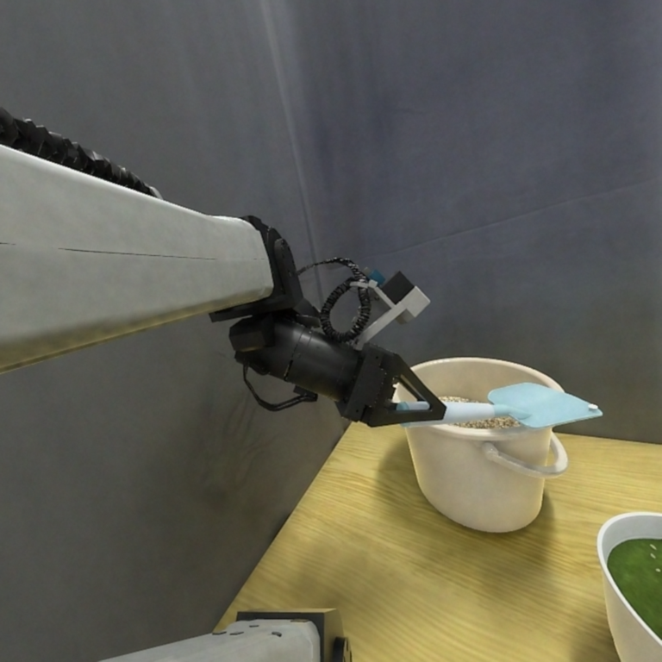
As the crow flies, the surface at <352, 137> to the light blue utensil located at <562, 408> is 0.583 m.
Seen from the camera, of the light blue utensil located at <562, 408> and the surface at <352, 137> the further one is the surface at <352, 137>.
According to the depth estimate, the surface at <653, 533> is 0.223 m from the camera.
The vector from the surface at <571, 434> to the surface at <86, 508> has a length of 0.723 m.
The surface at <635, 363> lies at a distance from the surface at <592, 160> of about 0.323 m.
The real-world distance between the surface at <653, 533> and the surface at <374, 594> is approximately 0.287 m.
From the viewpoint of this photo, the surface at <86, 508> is 0.218 m away.
